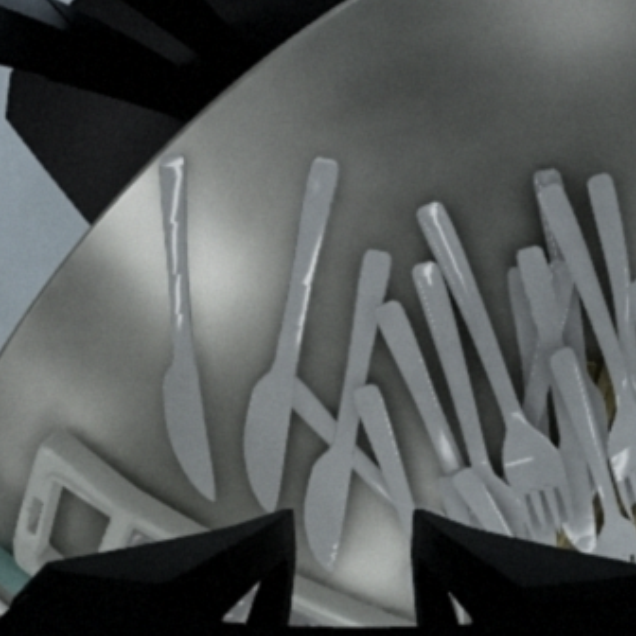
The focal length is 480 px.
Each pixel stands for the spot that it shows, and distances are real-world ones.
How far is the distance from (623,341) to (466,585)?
0.153 m

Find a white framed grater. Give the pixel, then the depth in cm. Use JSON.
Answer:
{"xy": [55, 453], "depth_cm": 20.4}

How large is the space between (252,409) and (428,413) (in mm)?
75

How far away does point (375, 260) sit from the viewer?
0.184 m

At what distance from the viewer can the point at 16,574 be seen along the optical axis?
244 mm

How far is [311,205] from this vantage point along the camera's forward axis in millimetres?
181

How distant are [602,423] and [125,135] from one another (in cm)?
76.2

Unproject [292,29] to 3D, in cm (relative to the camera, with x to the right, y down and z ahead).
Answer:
(-4.7, -44.0, 64.3)

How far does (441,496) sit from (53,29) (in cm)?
43.5

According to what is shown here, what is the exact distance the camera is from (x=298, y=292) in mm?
191

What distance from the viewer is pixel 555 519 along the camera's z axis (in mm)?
188

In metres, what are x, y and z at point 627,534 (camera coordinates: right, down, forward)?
(0.161, 0.106, 0.192)

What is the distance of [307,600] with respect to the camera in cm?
21.5

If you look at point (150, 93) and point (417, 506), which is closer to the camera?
point (417, 506)

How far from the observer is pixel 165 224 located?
0.188m

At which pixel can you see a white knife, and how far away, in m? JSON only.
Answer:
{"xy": [182, 436], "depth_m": 0.212}

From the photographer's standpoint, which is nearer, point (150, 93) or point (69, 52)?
point (69, 52)

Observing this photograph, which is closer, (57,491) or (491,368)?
(491,368)

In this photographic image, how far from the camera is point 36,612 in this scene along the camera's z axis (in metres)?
0.036
